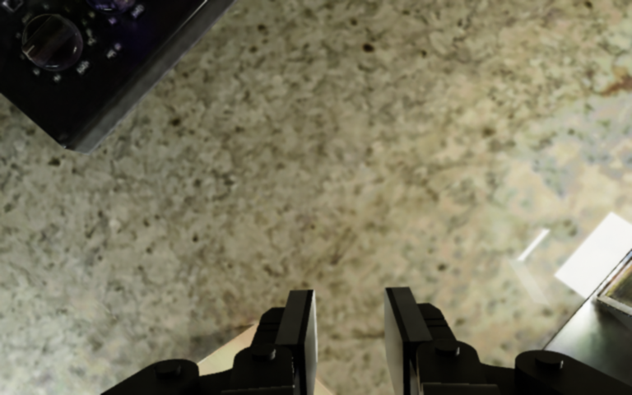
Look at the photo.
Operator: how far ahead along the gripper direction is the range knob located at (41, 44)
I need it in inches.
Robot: Approximately 14 in.
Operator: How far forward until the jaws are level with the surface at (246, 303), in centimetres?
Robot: It's 40 cm.
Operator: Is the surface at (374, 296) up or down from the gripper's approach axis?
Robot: To aim directly at the surface at (374, 296), the end effector must shift, in its own frame, down.
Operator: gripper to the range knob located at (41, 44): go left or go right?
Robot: Confirmed: left.
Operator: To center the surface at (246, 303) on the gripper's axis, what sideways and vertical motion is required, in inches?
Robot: The in-plane displacement from the gripper axis to the surface at (246, 303) amounts to 4 in to the left and 6 in down.
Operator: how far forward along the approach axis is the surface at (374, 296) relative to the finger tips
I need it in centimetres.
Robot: 40 cm.
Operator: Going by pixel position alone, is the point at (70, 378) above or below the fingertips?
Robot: In the image, the point at (70, 378) is below the fingertips.
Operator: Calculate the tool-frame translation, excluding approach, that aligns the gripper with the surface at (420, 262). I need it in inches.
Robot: You'd move 3 in to the right and 4 in down.
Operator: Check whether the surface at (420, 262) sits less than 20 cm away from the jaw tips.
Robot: No.
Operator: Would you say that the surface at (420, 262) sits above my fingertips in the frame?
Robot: Yes.
